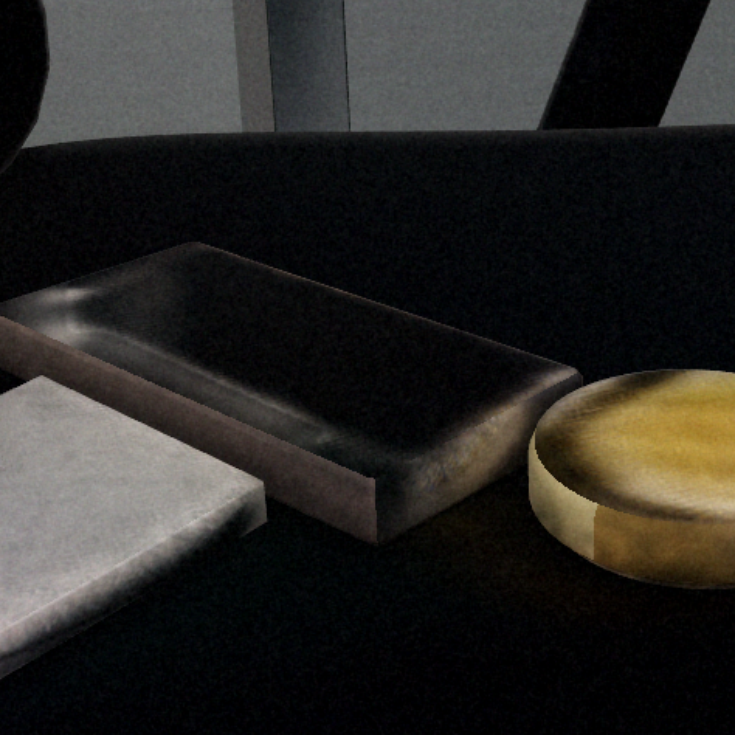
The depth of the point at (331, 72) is ninety-four centimetres.
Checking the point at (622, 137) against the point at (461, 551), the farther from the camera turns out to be the point at (622, 137).
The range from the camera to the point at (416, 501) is forty-three centimetres.
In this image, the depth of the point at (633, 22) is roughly sixty-nine centimetres.
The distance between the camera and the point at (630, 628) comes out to thirty-nine centimetres.
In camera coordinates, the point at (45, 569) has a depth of forty centimetres.
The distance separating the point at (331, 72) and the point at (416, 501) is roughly fifty-five centimetres.
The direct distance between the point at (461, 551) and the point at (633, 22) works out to thirty-four centimetres.
